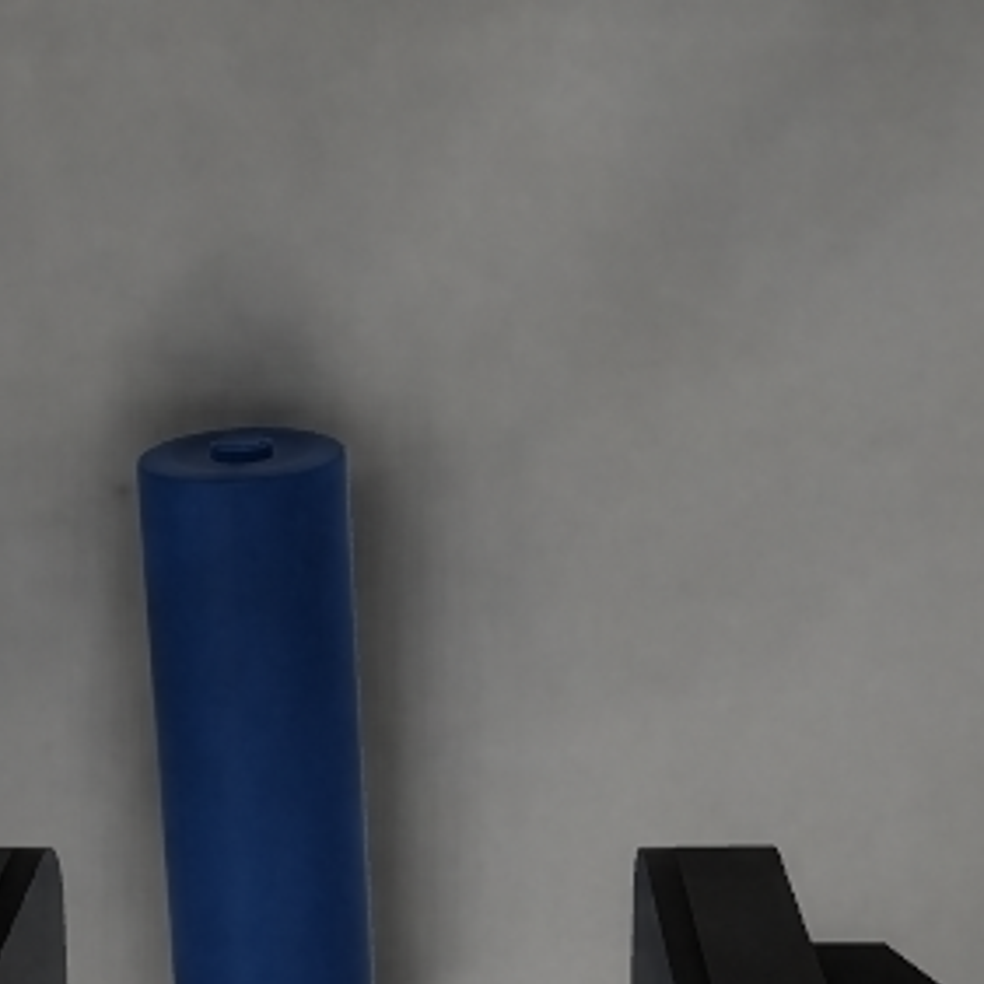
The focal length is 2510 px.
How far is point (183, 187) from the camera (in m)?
0.18
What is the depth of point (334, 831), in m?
0.18
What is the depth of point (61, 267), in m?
0.18
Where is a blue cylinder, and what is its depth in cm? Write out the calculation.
Pixel: (257, 870)
Opposite edges: (161, 788), (363, 777)
Span in pixels = √((363 - 161)² + (788 - 777)²) = 202 px
Physical span ≈ 1.4 cm
Depth = focal length · physical span / span in pixels = 2510 · 1.4 / 202 = 17.4 cm
